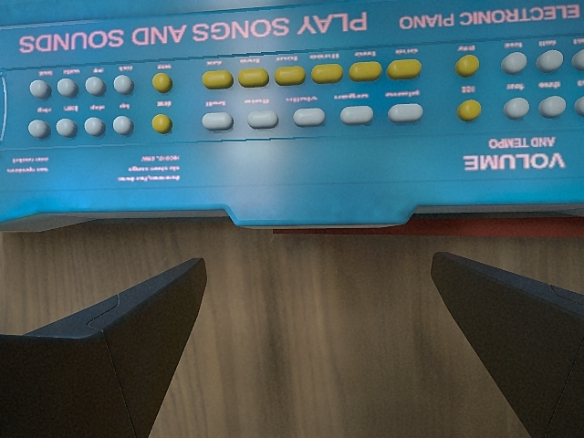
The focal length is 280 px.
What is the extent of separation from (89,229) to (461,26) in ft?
0.737

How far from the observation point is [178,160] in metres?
0.100

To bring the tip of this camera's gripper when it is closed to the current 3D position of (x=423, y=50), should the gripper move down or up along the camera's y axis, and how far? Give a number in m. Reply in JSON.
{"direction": "up", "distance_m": 0.077}

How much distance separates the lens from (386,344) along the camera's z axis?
184 millimetres

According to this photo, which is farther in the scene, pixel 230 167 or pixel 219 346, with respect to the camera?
pixel 219 346

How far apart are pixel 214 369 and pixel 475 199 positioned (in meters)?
0.182

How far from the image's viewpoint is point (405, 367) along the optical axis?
184 millimetres

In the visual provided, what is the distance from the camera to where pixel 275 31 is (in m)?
0.100

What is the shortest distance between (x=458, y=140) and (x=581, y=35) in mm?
52

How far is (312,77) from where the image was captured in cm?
9.7

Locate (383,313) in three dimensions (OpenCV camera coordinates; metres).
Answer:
(0.059, 0.061, 0.183)

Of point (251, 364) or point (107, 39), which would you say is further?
point (251, 364)

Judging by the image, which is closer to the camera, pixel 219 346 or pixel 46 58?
pixel 46 58

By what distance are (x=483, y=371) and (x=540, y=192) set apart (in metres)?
0.146

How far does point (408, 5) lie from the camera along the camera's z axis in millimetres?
97

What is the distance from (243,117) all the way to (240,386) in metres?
0.173

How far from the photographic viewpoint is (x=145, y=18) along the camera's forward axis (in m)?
0.103

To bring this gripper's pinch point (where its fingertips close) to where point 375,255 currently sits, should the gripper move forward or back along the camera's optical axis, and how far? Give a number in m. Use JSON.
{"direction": "forward", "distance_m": 0.073}

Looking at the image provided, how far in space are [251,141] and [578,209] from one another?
0.422 ft

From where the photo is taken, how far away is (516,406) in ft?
0.241

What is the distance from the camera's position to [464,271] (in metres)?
0.088

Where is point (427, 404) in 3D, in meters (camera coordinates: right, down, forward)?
(0.088, 0.121, 0.185)

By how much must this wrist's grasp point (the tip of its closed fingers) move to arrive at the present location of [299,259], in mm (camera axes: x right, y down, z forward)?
(-5, 8, 75)

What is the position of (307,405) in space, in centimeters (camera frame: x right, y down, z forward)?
(1.0, 12.4, 18.7)

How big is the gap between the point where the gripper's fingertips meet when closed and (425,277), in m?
0.107
